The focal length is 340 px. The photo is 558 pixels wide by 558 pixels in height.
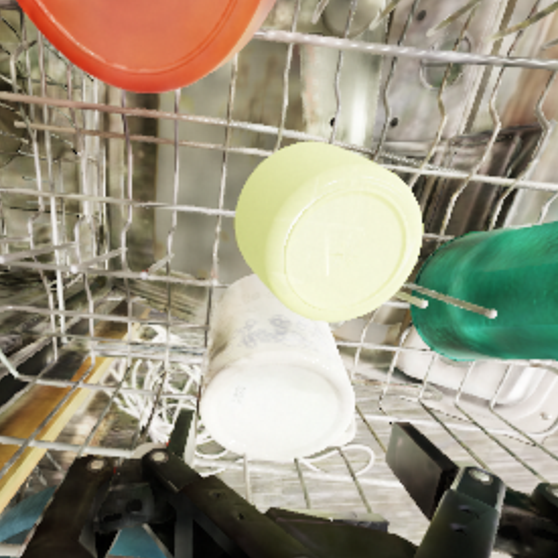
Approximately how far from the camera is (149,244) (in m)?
0.57

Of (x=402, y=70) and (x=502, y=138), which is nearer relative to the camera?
(x=502, y=138)

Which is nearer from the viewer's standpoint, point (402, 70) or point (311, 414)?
point (311, 414)

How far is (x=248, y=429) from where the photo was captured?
0.18 metres

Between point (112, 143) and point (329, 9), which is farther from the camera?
point (112, 143)

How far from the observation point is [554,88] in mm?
323

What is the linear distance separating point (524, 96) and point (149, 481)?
1.189ft

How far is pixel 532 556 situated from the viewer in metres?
0.10

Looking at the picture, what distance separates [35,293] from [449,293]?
0.53 metres

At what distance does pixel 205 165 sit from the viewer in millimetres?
517

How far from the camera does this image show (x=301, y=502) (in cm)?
100.5

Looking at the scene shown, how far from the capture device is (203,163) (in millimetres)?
518

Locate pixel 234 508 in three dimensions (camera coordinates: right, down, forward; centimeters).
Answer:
(-1.1, 5.4, 6.9)

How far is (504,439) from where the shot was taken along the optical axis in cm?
107.2

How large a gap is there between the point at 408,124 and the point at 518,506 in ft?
1.08

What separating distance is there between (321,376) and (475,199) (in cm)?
22.9

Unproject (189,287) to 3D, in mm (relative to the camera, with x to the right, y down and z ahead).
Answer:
(-146, 21, 523)
